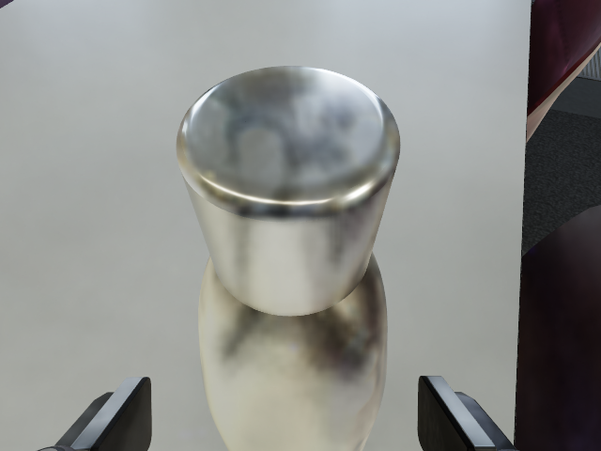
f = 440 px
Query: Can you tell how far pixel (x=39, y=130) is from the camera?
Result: 47.4 cm
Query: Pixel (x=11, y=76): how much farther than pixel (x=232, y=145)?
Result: 46.5 cm
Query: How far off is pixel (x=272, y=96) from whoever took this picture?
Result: 8.4 cm
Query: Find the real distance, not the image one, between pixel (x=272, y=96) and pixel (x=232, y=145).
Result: 1.5 cm
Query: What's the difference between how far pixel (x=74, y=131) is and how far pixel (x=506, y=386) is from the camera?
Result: 17.3 cm
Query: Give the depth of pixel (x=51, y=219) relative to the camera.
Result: 39.4 cm
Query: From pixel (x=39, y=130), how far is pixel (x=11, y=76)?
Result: 12.8 cm
